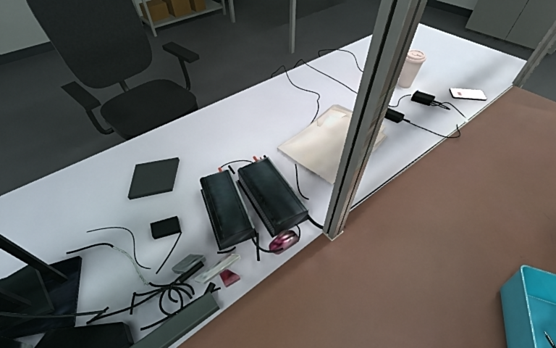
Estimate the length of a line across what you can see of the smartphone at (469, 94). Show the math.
Physical size ≈ 14.9 cm
Edge pixels: (450, 93), (485, 95)
Size in the image = √((485 − 450)² + (95 − 93)²) = 35 px
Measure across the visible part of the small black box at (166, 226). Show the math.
Physical size ≈ 7.9 cm
Edge pixels: (151, 231), (179, 223)
Size in the image = √((179 − 151)² + (231 − 223)²) = 29 px
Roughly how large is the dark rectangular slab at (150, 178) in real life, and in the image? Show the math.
Physical size ≈ 14.5 cm
Edge pixels: (131, 182), (176, 174)
Size in the image = √((176 − 131)² + (182 − 174)²) = 46 px
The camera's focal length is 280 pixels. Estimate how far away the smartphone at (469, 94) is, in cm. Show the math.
Distance = focal length × physical size ÷ size in the image = 280 × 14.9 ÷ 35 = 119.2 cm
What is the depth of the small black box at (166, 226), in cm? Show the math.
Distance = focal length × physical size ÷ size in the image = 280 × 7.9 ÷ 29 = 76.3 cm
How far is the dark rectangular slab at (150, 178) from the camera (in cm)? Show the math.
Distance = focal length × physical size ÷ size in the image = 280 × 14.5 ÷ 46 = 88.3 cm
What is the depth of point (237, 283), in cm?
71.0
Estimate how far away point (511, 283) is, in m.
0.648
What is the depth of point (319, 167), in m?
0.947
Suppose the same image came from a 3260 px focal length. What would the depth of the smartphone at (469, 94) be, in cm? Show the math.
Distance = focal length × physical size ÷ size in the image = 3260 × 14.9 ÷ 35 = 1387.8 cm
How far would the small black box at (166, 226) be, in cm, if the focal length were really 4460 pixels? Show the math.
Distance = focal length × physical size ÷ size in the image = 4460 × 7.9 ÷ 29 = 1215.0 cm
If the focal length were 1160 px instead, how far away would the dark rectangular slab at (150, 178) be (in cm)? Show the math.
Distance = focal length × physical size ÷ size in the image = 1160 × 14.5 ÷ 46 = 365.7 cm
